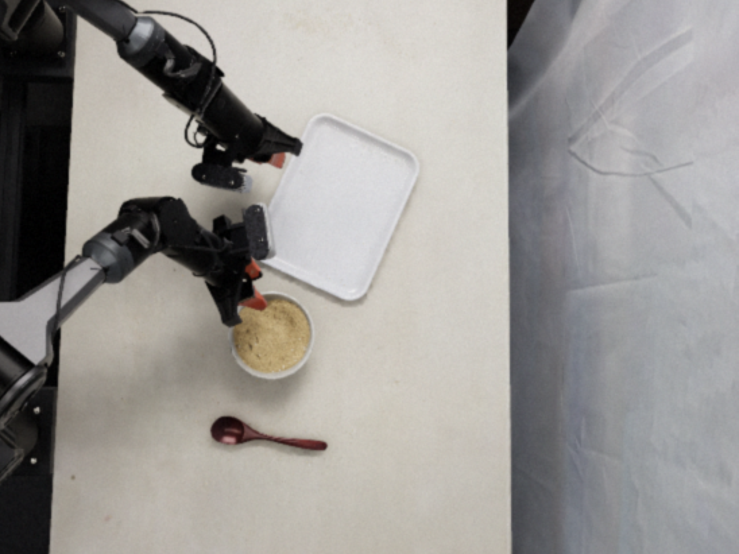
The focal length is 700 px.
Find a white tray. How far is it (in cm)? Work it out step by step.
Pixel: (328, 193)
Edges: (302, 281), (370, 132)
Size in the image = sqrt((370 - 302)**2 + (281 - 132)**2) = 164 px
True size ~ 26.1 cm
Depth = focal length * true size / size in the image = 700 * 26.1 / 164 = 111.4 cm
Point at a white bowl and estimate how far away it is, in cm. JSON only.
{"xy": [282, 297], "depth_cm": 103.4}
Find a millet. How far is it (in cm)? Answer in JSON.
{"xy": [239, 330], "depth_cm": 102.7}
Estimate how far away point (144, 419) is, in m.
1.052
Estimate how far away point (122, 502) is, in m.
1.038
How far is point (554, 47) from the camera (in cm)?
133.1
